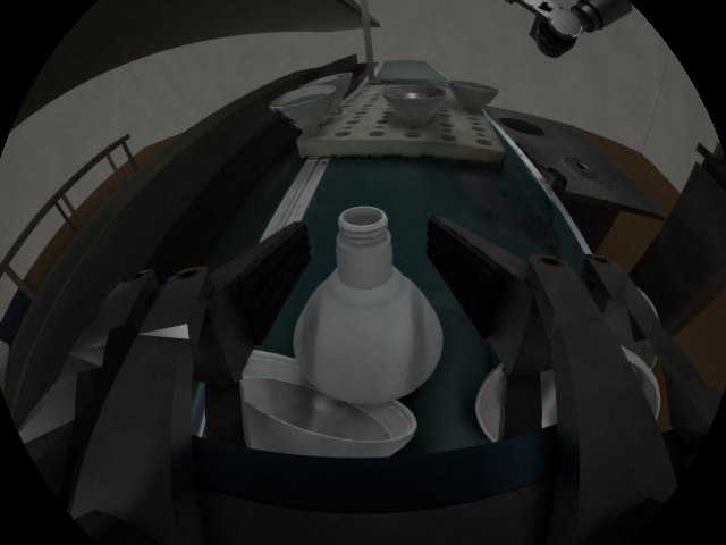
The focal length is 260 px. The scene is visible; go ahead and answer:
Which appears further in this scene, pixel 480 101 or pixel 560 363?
pixel 480 101

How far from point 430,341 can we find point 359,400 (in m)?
0.062

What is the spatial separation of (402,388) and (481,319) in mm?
111

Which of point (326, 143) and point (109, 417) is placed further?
point (326, 143)

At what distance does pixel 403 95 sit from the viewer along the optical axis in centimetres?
43.3

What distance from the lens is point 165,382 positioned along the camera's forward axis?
19 millimetres

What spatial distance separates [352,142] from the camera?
40.0cm

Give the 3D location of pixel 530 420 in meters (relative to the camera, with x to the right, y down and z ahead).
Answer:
(0.033, 0.030, 0.039)

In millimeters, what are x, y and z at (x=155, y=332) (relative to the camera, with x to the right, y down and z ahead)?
(-28, 8, 27)

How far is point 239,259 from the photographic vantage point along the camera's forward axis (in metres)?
0.071

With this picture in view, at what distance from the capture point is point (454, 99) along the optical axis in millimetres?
574

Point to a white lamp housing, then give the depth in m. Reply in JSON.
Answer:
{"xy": [410, 101], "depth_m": 0.361}

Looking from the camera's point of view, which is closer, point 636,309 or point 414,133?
point 636,309

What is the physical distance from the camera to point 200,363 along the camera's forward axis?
50 mm

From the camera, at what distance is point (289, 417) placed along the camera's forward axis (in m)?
0.160

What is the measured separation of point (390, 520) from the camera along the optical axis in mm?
12

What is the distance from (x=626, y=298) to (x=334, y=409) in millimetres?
185

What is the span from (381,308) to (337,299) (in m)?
0.027
